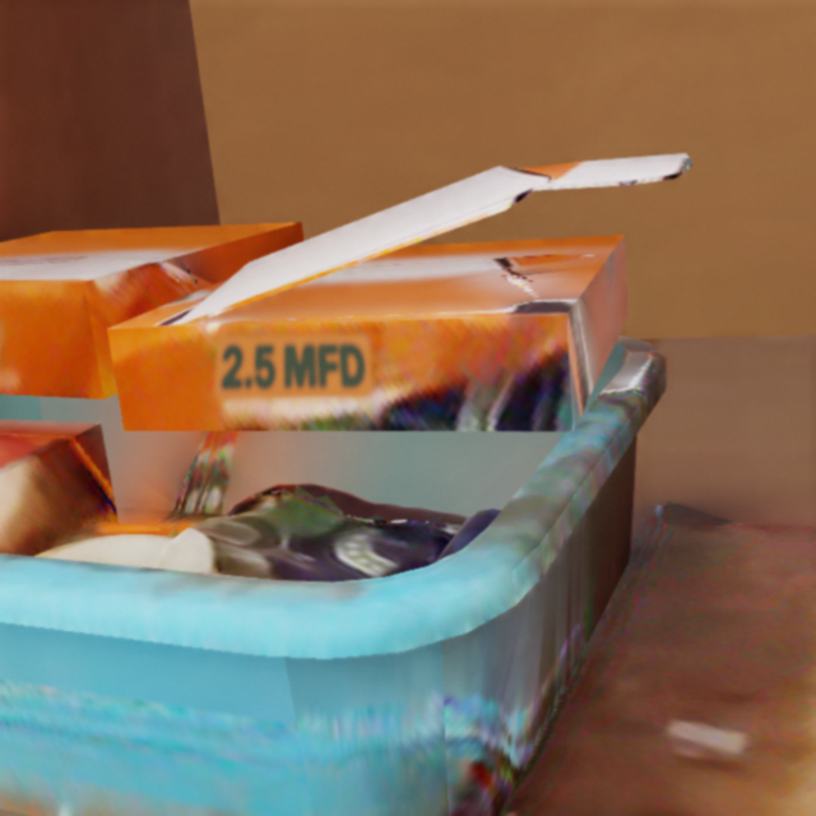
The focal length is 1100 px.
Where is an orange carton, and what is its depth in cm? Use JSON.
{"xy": [250, 356], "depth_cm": 24.4}
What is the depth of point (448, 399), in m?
0.23
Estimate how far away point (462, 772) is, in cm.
18.3
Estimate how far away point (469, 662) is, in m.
0.18
